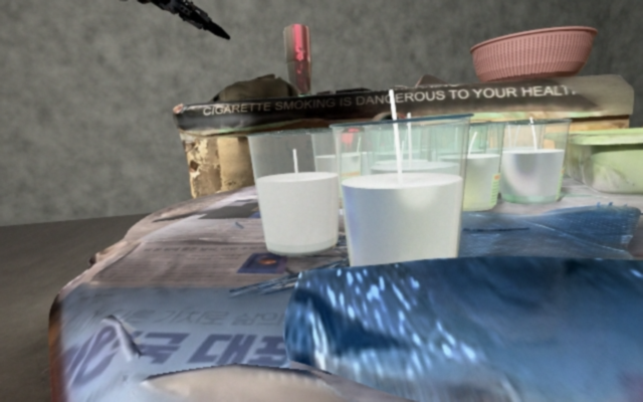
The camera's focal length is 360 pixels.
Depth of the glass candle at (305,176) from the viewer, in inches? About 9.2 inches
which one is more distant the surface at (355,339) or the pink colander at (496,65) The pink colander at (496,65)
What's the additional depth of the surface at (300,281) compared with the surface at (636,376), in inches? About 2.4 inches
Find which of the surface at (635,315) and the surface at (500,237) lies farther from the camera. The surface at (500,237)
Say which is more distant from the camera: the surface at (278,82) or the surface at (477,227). The surface at (278,82)
